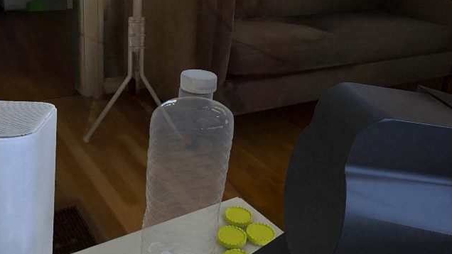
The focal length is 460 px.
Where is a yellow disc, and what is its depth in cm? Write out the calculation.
Location: (258, 233)
Edge pixels: (246, 234), (275, 234)
Apparent size = 275 − 246 = 29 px
Actual size ≈ 3.2 cm
Depth = focal length × actual size ÷ apparent size = 460 × 3.2 ÷ 29 = 50.8 cm
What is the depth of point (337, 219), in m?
0.149
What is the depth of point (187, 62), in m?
1.883
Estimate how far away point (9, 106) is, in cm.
29.6
